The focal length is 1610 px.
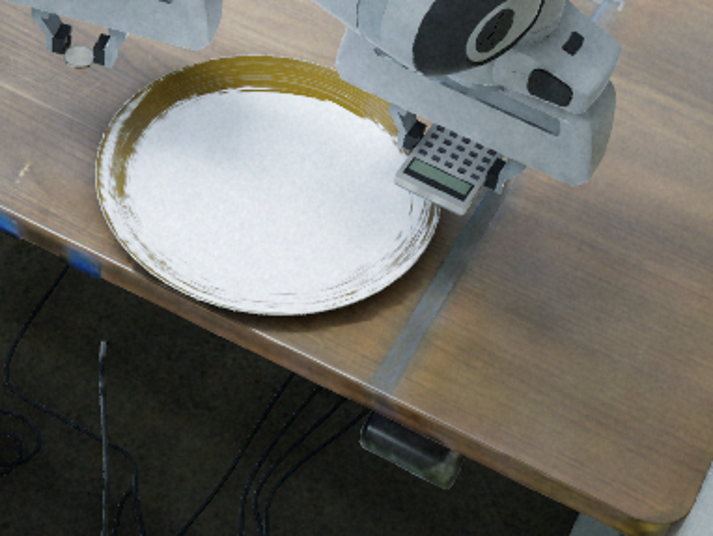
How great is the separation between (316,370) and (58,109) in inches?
12.00

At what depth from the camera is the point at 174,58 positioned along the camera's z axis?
1.299 metres

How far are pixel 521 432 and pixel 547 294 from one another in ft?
0.414

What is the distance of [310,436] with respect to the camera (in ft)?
6.960

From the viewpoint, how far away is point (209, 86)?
1273 mm

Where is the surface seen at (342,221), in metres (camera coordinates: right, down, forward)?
(-0.011, -0.035, 1.209)

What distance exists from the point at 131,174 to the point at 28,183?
77mm

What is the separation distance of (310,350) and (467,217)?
180mm

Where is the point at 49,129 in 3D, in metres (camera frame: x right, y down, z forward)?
(-0.238, -0.107, 1.233)

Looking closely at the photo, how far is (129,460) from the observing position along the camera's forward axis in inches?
80.81

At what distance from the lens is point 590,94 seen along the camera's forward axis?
3.476 ft

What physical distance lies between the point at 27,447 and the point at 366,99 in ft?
3.130

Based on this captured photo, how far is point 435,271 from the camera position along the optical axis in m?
1.195

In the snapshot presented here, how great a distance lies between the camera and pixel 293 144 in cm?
125.2

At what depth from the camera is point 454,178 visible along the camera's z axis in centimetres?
118.0

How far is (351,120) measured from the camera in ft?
4.180

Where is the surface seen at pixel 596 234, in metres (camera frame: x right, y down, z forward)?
(0.182, -0.026, 1.239)
